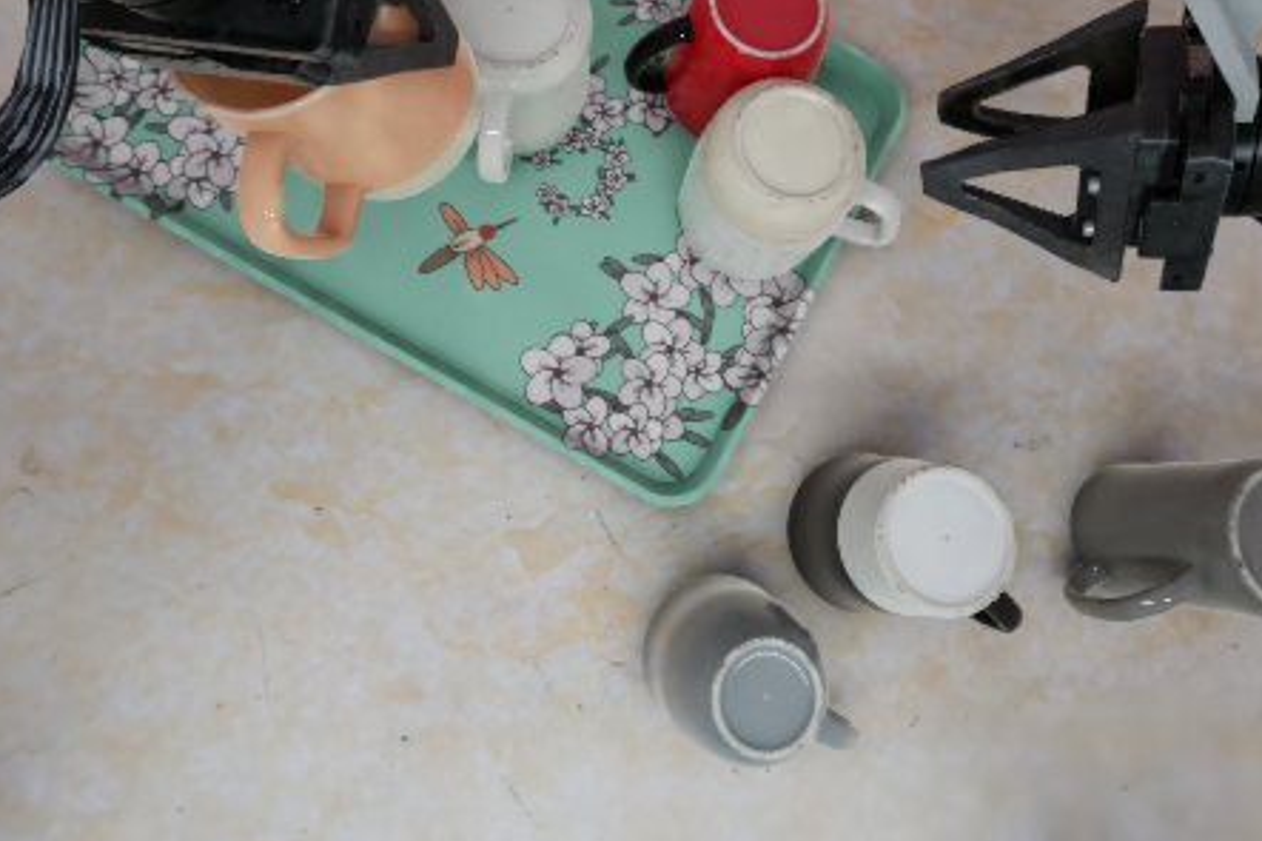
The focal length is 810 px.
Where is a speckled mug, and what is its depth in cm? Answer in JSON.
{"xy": [781, 198], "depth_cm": 39.4}
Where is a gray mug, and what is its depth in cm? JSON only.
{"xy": [1200, 557], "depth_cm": 39.2}
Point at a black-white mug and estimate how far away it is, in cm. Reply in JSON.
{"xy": [861, 525], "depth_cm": 37.9}
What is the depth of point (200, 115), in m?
0.46
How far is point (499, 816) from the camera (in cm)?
41.2
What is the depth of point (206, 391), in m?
0.43
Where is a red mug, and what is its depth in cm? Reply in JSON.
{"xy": [756, 21], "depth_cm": 42.7}
